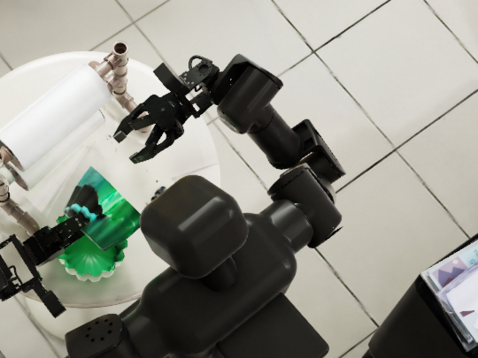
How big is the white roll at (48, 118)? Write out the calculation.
Physical span ≈ 23.9 cm
Edge pixels: (10, 150), (100, 76)
Span in pixels = √((100 - 10)² + (150 - 76)²) = 117 px
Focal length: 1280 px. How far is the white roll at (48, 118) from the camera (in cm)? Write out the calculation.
Depth = focal length · physical span / span in pixels = 1280 · 23.9 / 117 = 261.5 cm
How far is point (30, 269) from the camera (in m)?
2.474
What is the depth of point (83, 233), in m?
2.558
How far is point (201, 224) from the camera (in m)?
2.130
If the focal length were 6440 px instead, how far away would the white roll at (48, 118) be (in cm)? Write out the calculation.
Depth = focal length · physical span / span in pixels = 6440 · 23.9 / 117 = 1315.5 cm
